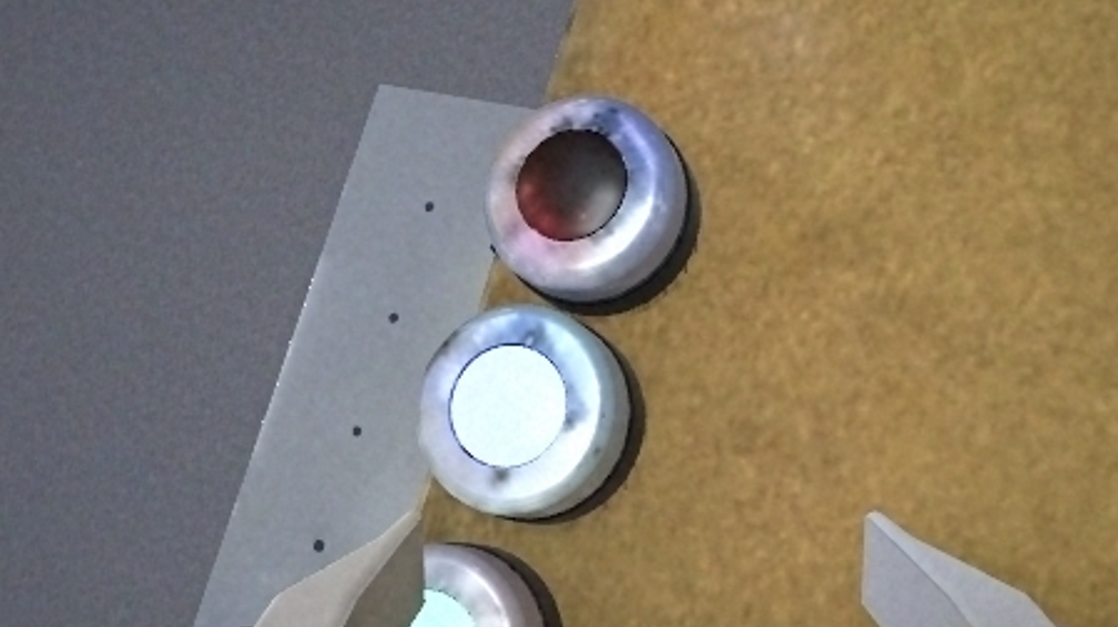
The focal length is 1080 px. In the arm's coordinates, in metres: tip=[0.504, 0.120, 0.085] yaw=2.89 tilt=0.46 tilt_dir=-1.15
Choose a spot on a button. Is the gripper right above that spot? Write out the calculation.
Button: at (658, 200)
Where the gripper would land: (777, 571)
Gap right in the picture ≈ -0.030 m
Gap up in the picture ≈ 0.116 m
Picture right, in the arm's axes = (cos(yaw), sin(yaw)) = (cos(2.89), sin(2.89)) = (-0.969, 0.249)
Picture up, in the arm's axes = (-sin(yaw), cos(yaw)) = (-0.249, -0.969)
Move = gap right × picture right + gap up × picture up = -0.030 × (-0.969, 0.249) + 0.116 × (-0.249, -0.969) = (0.000, -0.120) m
New position = tip + move = (0.504, 0.120) + (0.000, -0.120) = (0.504, 0.000) m
Distance to move = √(0.000² + (-0.120)²) = 0.120 m
Lined up (within 0.02 m)? 0.120 ≥ 0.02, so no
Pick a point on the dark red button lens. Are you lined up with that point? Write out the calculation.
Dark red button lens: at (561, 192)
Where the gripper would land: (777, 571)
Gap right in the picture ≈ -0.061 m
Gap up in the picture ≈ 0.121 m
Picture right, in the arm's axes = (cos(yaw), sin(yaw)) = (cos(2.89), sin(2.89)) = (-0.969, 0.249)
Picture up, in the arm's axes = (-sin(yaw), cos(yaw)) = (-0.249, -0.969)
Move = gap right × picture right + gap up × picture up = -0.061 × (-0.969, 0.249) + 0.121 × (-0.249, -0.969) = (0.029, -0.132) m
New position = tip + move = (0.504, 0.120) + (0.029, -0.132) = (0.533, -0.012) m
Distance to move = √(0.029² + (-0.132)²) = 0.135 m
Lined up (within 0.02 m)? 0.135 ≥ 0.02, so no
